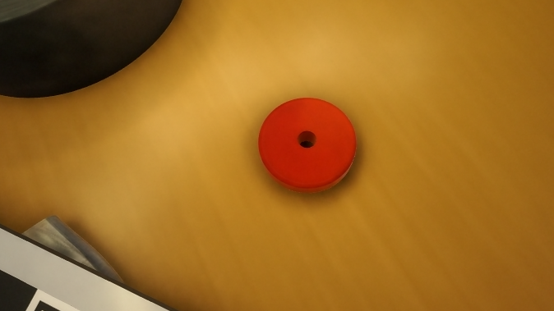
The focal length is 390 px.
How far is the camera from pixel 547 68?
0.534 ft

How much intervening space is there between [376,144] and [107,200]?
108 millimetres

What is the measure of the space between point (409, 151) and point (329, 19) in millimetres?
71

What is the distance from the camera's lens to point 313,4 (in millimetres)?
181

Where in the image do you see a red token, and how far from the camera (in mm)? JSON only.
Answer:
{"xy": [307, 123], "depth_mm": 147}

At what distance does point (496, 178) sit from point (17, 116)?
0.198 meters

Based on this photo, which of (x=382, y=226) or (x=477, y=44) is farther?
(x=477, y=44)

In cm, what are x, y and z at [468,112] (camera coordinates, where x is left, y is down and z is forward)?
(-7.7, -1.8, 15.7)

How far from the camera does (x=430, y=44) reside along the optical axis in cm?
17.0

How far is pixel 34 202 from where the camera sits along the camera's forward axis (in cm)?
15.2

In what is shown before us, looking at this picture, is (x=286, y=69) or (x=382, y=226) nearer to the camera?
(x=382, y=226)

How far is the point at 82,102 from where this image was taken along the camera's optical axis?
167 millimetres

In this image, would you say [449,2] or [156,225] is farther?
[449,2]

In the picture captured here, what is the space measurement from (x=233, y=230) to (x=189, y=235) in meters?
0.017

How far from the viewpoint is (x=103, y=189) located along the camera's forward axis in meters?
0.153

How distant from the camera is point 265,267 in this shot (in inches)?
5.47

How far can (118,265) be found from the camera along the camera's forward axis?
14.2 cm

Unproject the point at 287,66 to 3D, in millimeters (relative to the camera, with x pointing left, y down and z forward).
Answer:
(-4, -39, 169)
